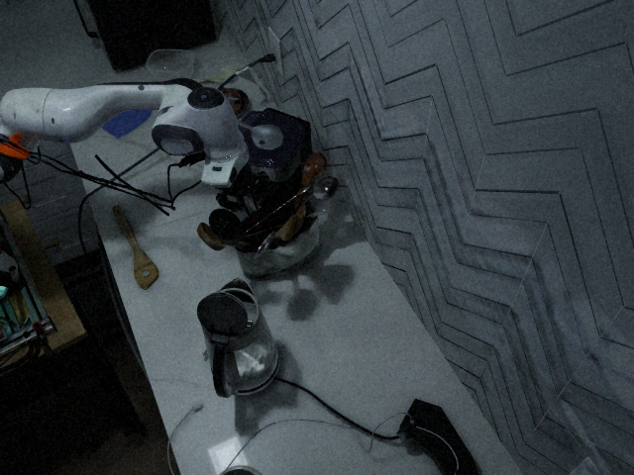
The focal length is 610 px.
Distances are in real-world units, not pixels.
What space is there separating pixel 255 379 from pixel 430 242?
48.2cm

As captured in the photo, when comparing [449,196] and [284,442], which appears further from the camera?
[284,442]

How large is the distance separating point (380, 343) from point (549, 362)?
0.511m

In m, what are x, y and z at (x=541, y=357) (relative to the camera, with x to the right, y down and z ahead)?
(0.369, 0.198, 1.010)

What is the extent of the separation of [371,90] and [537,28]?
53.2 cm

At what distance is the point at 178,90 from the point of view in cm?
129.3

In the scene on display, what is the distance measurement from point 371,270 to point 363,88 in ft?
1.634

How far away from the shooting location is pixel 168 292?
1.557m

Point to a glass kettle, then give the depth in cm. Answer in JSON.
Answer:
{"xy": [253, 352], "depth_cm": 127.2}

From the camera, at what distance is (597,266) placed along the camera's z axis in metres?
0.788

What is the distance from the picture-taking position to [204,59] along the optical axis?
2114 millimetres

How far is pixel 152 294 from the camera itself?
1.556 metres

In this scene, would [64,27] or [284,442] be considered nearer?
[284,442]

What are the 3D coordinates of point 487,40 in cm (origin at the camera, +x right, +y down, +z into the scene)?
(22.8, -26.4, 82.1)

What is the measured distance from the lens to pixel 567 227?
2.676 feet

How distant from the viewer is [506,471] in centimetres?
126.6

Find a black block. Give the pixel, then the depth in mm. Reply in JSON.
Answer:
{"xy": [425, 422], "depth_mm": 1301}

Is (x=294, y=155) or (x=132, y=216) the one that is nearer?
(x=294, y=155)

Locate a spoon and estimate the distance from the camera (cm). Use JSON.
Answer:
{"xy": [271, 132], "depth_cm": 150.4}

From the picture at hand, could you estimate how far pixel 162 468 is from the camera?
86.43 inches
